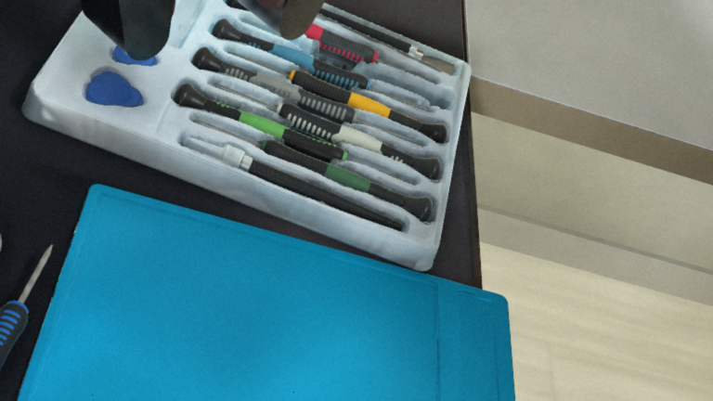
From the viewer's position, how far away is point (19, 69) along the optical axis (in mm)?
577

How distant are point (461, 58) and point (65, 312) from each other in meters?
0.36

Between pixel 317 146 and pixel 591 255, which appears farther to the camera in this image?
pixel 591 255

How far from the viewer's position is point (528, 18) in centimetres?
81.1

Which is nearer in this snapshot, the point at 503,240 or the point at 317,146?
the point at 317,146

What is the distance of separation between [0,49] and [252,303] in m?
0.21

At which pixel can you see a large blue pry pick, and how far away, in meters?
[111,84], 0.568 meters

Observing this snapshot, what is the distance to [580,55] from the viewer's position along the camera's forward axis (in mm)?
798

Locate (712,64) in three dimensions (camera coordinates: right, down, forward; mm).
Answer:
(288, -110, 859)

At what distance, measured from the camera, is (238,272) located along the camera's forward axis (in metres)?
0.53

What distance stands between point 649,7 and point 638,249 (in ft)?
3.14

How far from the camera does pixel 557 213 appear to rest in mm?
1739

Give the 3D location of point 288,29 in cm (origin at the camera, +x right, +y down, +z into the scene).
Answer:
(-3.1, -7.7, 47.8)

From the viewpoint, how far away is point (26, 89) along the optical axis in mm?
568

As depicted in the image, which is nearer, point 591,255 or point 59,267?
point 59,267

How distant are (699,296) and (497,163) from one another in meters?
0.47

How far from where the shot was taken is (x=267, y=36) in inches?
25.37

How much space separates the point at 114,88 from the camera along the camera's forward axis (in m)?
0.57
